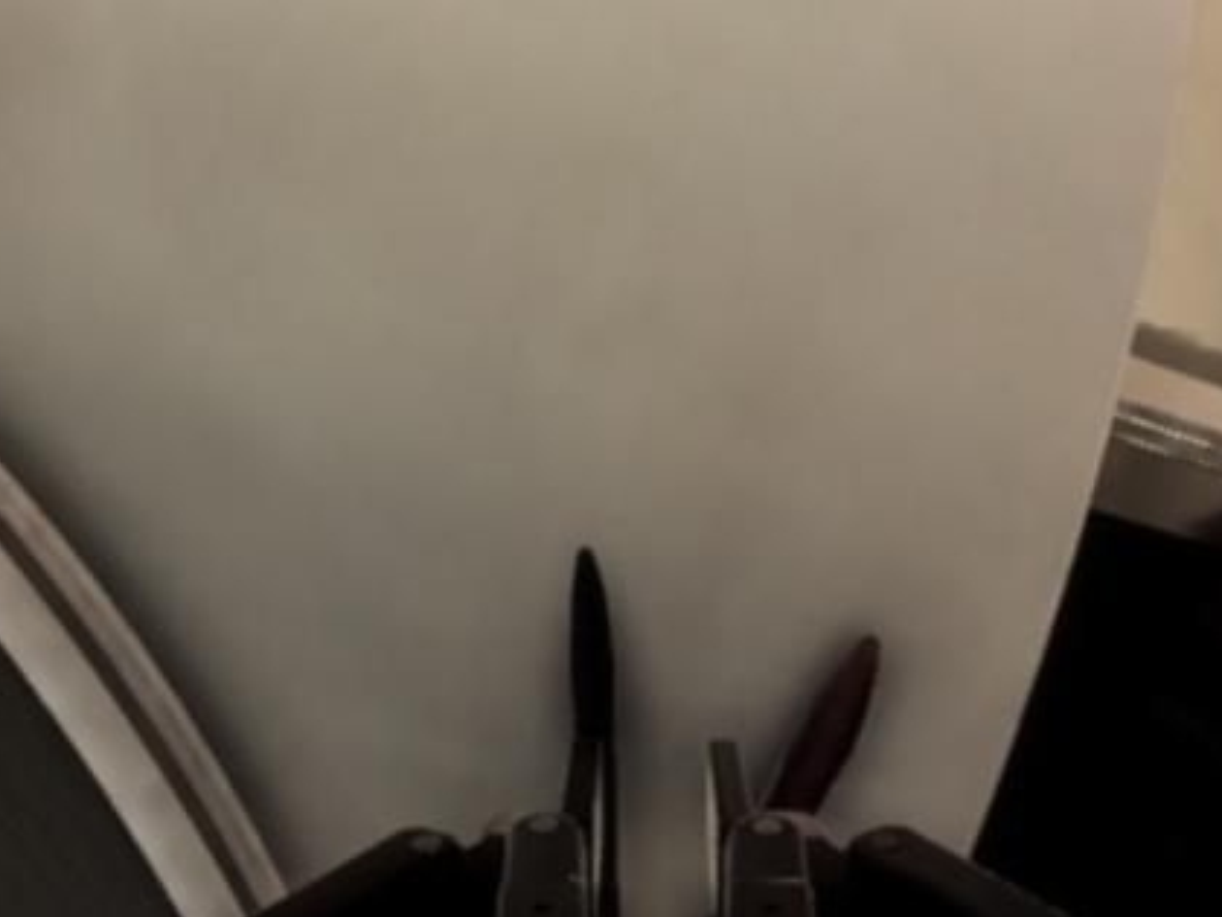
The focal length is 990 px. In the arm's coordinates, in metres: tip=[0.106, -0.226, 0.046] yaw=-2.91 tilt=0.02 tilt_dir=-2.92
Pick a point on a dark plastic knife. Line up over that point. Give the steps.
Dark plastic knife: at (836, 729)
Going straight down, the gripper lands at: (653, 757)
Gap right in the image: about 0.038 m
Gap up in the image: about 0.009 m
Image right, in the arm's axes = (cos(yaw), sin(yaw)) = (cos(-2.91), sin(-2.91)) = (-0.973, -0.230)
Image up, in the arm's axes = (-sin(yaw), cos(yaw)) = (0.230, -0.973)
Move = gap right * image right + gap up * image up = 0.038 * (-0.973, -0.230) + 0.009 * (0.230, -0.973) = (-0.035, -0.017) m
New position = tip + move = (0.106, -0.226) + (-0.035, -0.017) = (0.071, -0.243) m
Distance to move = sqrt((-0.035)^2 + (-0.017)^2) = 0.039 m
Lined up already (within 0.02 m)? 0.039 >= 0.02, so no
